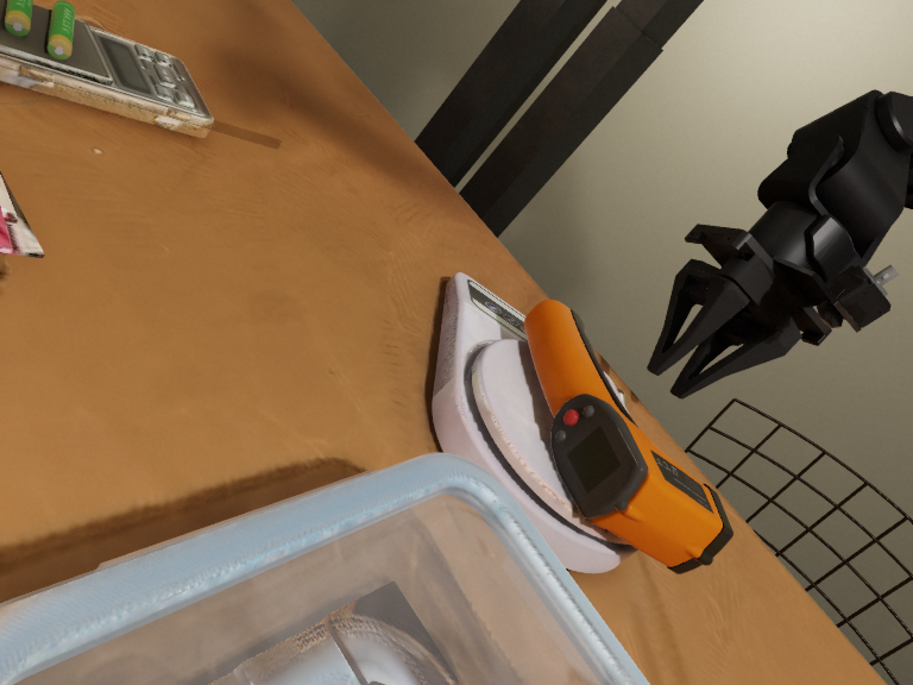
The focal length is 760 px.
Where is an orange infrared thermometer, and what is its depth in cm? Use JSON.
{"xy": [598, 472], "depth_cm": 33.9}
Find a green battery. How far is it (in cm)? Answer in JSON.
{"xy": [17, 20], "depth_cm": 34.8}
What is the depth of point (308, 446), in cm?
31.7
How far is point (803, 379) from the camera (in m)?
2.291
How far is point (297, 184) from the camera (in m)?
0.468
